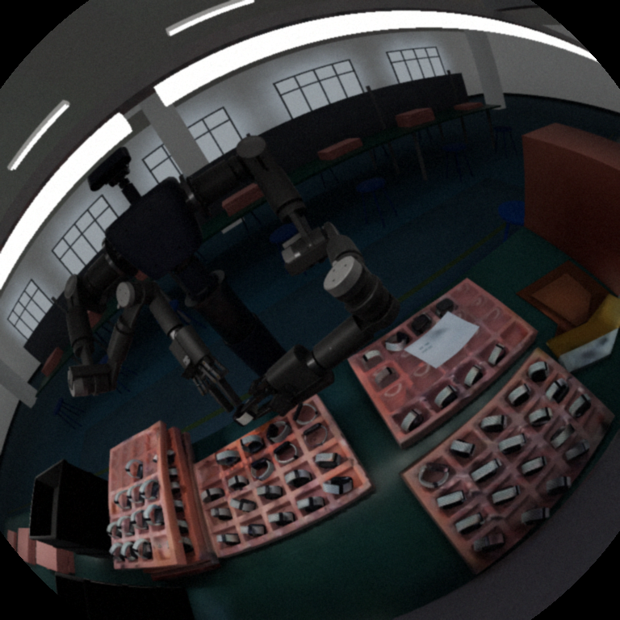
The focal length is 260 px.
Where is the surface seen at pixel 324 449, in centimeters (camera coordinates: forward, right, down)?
(59.1, 3.5, 34.7)

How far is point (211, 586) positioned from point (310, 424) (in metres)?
0.605

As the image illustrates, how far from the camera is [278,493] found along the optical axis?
0.533m

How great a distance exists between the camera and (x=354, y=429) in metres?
0.633

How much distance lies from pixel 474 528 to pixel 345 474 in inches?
13.05

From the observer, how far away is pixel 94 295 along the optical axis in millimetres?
727

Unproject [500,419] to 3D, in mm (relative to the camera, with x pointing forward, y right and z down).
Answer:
(427, 409, 236)

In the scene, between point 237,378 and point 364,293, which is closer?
point 364,293

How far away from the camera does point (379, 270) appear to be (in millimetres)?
2171

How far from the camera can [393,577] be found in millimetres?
328

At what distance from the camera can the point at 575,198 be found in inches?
19.10

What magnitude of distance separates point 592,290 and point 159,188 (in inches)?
54.38

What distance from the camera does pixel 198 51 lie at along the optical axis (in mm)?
132

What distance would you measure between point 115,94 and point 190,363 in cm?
51.5

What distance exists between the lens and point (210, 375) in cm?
51.9

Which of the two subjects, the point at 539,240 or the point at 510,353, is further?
the point at 539,240

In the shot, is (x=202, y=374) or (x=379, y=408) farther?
(x=379, y=408)
